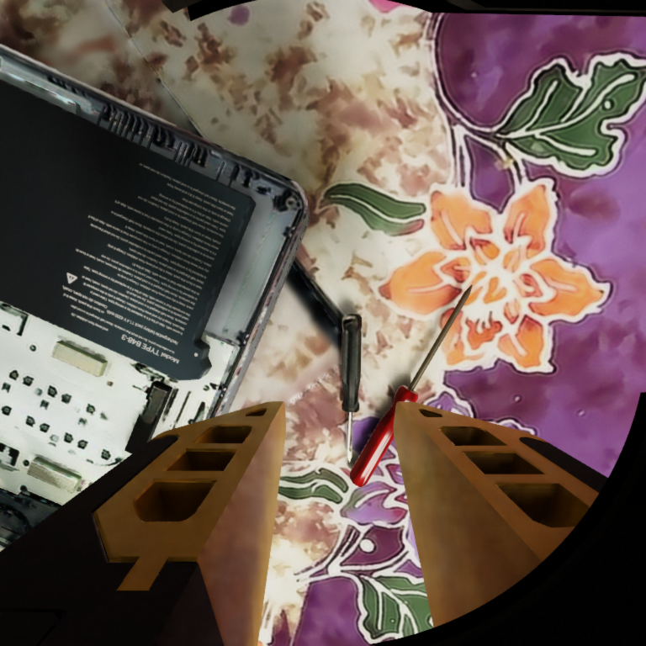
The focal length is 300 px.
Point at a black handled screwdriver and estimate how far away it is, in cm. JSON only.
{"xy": [351, 342], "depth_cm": 14.7}
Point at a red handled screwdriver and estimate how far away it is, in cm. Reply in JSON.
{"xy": [379, 449], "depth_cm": 15.1}
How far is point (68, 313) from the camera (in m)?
0.128
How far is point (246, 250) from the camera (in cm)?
13.4
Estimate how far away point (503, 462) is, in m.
0.063
